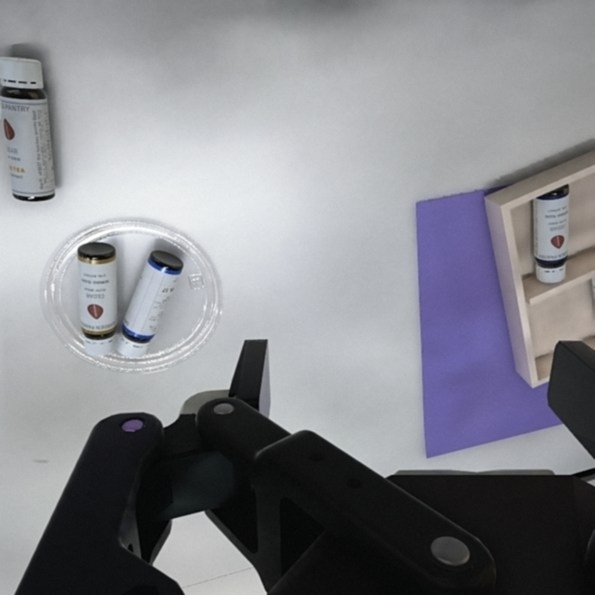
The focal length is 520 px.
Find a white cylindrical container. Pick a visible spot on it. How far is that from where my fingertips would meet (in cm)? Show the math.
Where the fingertips would meet: at (401, 351), depth ≈ 17.1 cm
White cylindrical container: at (16, 110), depth ≈ 28.7 cm
Forward = object depth − fingertip depth = 28.7 − 17.1 = 11.6 cm
Right of the fingertips ≈ -18.8 cm
Down from the fingertips ≈ -12.0 cm
Straight-line distance = √(forward² + right² + down²) = √(11.6² + (-18.8)² + (-12.0)²) = 25.1 cm
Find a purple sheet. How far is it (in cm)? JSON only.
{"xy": [466, 373], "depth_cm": 46.8}
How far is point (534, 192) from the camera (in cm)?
36.8
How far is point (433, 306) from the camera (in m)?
0.428
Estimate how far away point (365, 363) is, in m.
0.444
